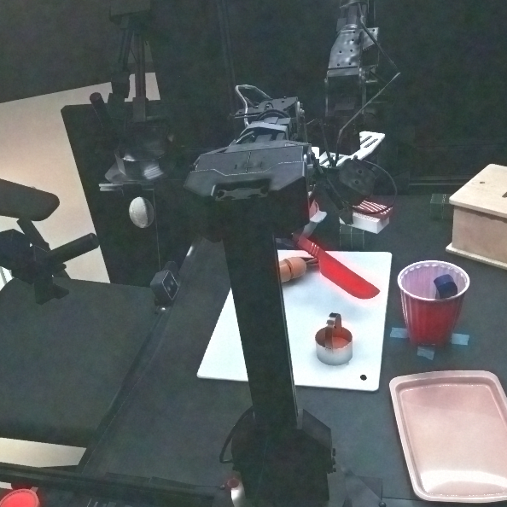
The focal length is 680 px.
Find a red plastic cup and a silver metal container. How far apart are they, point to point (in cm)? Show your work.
Red plastic cup: at (426, 321), depth: about 99.1 cm
Silver metal container: at (342, 353), depth: about 102.0 cm
Offset in the image plane: about 12.6 cm
Depth offset = 102.0 - 99.1 = 2.9 cm
Total distance = sqrt(offset in the image plane^2 + depth offset^2) = sqrt(12.6^2 + 2.9^2) = 12.9 cm
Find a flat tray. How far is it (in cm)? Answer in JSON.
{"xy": [486, 439], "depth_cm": 88.2}
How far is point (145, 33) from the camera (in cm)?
158.3
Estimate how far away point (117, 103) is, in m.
1.459
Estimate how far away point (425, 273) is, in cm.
103.9
